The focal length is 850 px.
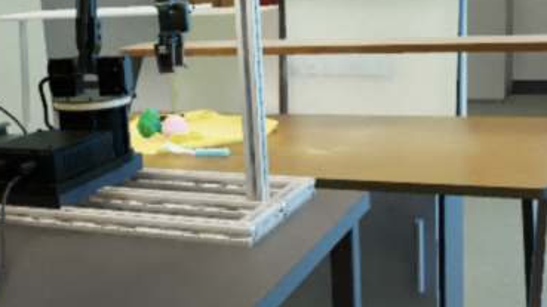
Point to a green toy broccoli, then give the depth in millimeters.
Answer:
(153, 120), 1376 millimeters

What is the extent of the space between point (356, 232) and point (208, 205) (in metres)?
0.181

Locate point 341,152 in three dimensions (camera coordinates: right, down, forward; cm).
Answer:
(9.9, -0.2, 124.1)

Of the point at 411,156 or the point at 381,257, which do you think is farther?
the point at 381,257

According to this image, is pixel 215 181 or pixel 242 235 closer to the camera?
pixel 242 235

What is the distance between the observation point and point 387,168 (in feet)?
3.713

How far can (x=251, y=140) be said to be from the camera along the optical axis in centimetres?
89.7

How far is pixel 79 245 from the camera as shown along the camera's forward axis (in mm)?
851

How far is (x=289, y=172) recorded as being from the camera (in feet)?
3.723

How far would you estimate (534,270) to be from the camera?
46.32 inches

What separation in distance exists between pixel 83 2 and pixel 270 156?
1.195ft

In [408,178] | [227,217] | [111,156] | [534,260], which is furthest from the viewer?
[534,260]

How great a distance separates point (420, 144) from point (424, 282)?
1.656 feet

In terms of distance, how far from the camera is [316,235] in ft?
2.781

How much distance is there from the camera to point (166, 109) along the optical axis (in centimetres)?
268.7

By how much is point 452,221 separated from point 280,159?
2.118 ft

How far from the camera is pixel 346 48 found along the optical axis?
4.764 feet

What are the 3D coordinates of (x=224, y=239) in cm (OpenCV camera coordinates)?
(-4.8, 8.4, 83.2)
